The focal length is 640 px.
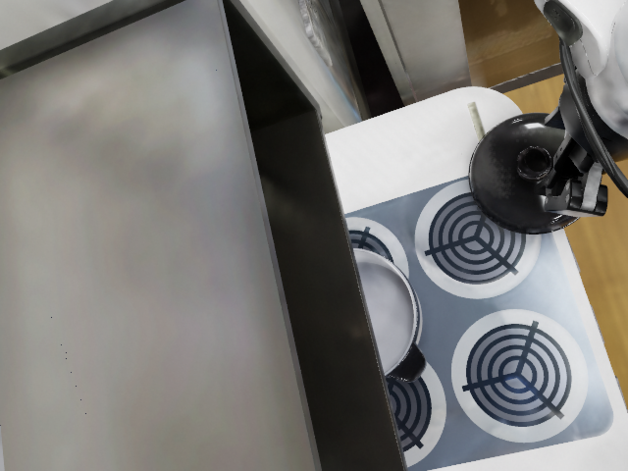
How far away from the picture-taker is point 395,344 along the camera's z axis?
0.614 m

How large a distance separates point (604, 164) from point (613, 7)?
0.288ft

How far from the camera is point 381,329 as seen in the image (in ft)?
2.040

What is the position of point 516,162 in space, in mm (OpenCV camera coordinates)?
(184, -66, 579)

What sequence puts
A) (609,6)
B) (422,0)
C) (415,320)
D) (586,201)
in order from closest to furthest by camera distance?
(609,6) → (586,201) → (415,320) → (422,0)

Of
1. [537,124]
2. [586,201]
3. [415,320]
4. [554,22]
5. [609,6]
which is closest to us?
[609,6]

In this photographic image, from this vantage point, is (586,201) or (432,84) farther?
(432,84)

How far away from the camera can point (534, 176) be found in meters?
0.572

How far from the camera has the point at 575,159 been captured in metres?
0.464

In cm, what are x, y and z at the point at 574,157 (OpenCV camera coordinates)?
(19.1, -5.7, 46.7)

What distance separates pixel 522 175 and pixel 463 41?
661 millimetres

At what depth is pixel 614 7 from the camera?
358 mm

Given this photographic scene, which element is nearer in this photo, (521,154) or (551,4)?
(551,4)

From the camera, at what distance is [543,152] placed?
573 millimetres

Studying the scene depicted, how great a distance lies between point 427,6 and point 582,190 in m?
0.667

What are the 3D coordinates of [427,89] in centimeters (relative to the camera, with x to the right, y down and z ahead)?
(23.2, -29.9, 130.8)

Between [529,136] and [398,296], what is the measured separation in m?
0.194

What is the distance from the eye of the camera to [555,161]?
0.489m

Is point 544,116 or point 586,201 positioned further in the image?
point 544,116

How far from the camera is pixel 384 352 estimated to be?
616 mm

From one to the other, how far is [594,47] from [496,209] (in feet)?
0.817

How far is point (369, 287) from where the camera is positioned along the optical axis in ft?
2.079

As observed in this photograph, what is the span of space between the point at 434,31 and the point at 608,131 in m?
0.768
